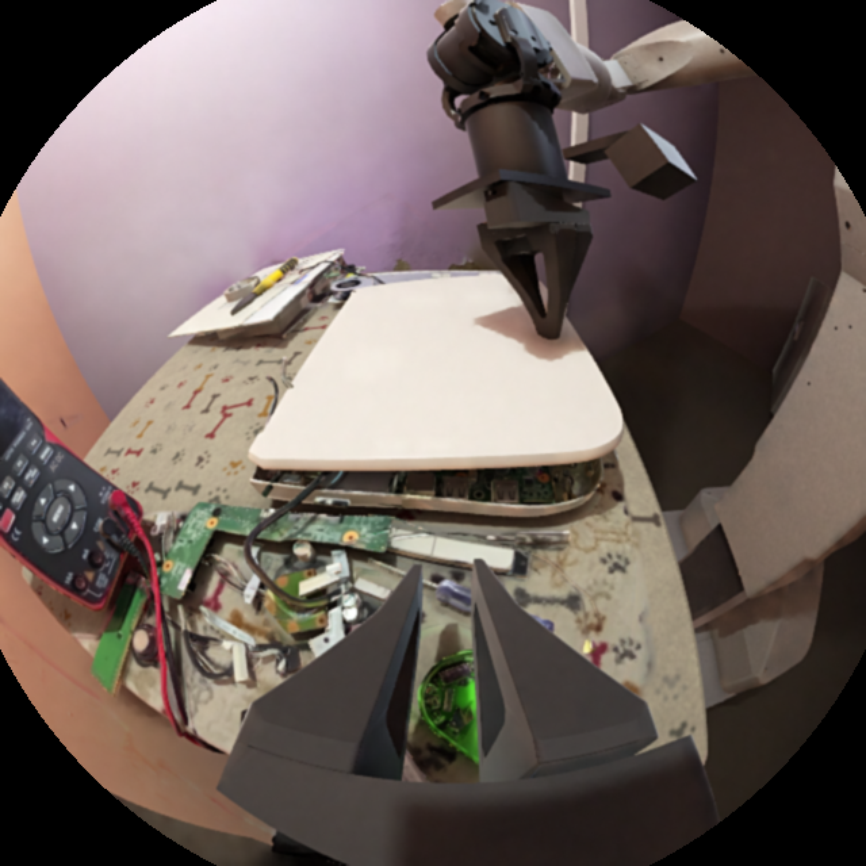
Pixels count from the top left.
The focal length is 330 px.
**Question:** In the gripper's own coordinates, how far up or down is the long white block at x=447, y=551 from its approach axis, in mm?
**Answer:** 24 millimeters down.

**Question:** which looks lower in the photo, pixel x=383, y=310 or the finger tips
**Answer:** The finger tips.

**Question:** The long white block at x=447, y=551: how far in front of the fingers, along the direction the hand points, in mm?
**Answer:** 39 millimeters.

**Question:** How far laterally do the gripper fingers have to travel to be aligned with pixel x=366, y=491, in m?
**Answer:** 0.041 meters to the left.

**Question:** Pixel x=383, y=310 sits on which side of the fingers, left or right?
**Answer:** Left.

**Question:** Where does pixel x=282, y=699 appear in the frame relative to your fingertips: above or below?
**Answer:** Below.

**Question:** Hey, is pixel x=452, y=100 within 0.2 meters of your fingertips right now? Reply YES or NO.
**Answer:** NO.

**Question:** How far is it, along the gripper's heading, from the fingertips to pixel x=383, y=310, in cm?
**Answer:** 21.1 centimeters.

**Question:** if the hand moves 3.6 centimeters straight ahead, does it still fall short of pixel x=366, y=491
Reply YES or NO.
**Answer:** YES.

